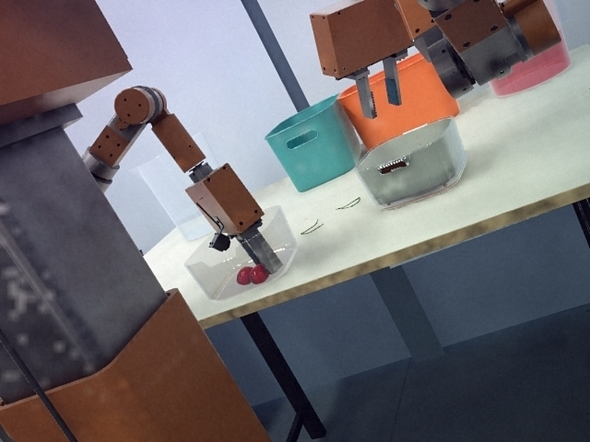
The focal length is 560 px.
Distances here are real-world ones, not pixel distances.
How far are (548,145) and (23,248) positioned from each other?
2.238 feet

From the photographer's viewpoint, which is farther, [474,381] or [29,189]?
[474,381]

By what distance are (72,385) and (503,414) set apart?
1.326 m

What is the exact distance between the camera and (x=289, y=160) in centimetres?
125.5

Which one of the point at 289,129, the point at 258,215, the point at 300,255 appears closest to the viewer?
the point at 258,215

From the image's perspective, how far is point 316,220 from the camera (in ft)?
3.336

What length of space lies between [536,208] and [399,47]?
324mm

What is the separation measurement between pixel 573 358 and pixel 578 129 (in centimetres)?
97.8

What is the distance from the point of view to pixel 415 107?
4.029 feet

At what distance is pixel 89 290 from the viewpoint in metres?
0.448

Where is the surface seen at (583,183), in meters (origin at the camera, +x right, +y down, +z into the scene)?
(0.319, -0.041, 0.624)

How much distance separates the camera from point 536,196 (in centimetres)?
65.2

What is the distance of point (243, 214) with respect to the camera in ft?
2.503

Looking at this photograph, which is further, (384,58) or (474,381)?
(474,381)

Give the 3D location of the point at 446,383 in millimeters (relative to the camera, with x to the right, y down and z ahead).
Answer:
(460, 493, 1707)

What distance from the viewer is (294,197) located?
1.284m

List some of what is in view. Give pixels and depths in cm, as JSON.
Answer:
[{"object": "teal basket", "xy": [330, 147], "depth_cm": 122.7}]

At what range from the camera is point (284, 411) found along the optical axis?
6.569 feet
